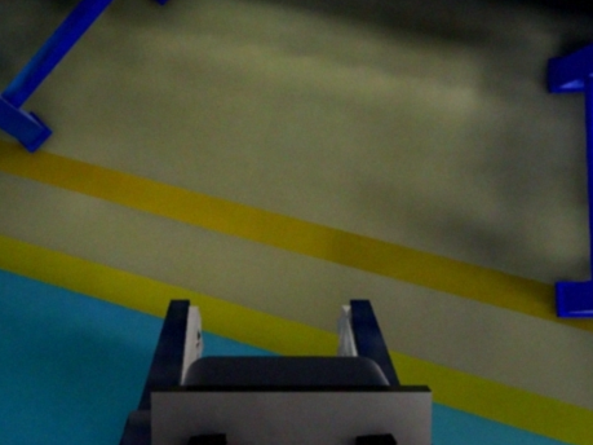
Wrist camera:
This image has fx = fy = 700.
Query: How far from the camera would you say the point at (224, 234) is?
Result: around 113.9 centimeters
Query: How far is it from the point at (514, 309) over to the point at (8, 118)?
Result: around 83.8 centimeters
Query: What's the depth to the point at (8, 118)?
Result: around 108.2 centimeters
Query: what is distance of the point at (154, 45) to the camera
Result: around 117.2 centimeters
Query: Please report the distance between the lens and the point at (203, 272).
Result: around 114.0 centimeters
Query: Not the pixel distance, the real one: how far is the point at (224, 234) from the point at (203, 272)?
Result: around 7.0 centimeters
